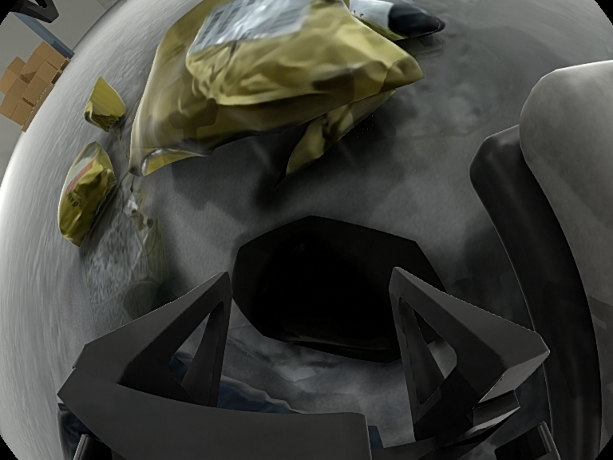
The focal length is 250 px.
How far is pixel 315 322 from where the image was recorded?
226 millimetres

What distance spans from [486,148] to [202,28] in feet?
1.114

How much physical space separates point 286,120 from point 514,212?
19.7 centimetres

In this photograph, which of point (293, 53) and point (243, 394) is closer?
point (293, 53)

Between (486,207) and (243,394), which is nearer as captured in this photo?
(486,207)

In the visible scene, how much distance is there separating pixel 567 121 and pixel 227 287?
0.193 metres

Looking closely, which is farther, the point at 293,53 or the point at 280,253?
the point at 280,253

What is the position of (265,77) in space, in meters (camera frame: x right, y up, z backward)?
(-0.030, 0.110, -0.158)

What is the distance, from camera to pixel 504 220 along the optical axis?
0.156m

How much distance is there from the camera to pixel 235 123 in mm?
202

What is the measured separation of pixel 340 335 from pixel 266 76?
0.225m

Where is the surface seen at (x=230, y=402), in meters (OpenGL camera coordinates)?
(-0.073, -0.166, -0.197)

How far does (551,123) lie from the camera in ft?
0.270

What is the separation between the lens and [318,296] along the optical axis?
226 millimetres

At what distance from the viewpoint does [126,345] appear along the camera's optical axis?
48 millimetres

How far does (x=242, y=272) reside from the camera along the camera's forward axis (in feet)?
0.863

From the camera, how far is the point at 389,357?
20.8cm

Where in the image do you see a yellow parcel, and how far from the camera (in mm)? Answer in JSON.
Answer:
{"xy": [94, 188], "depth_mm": 354}
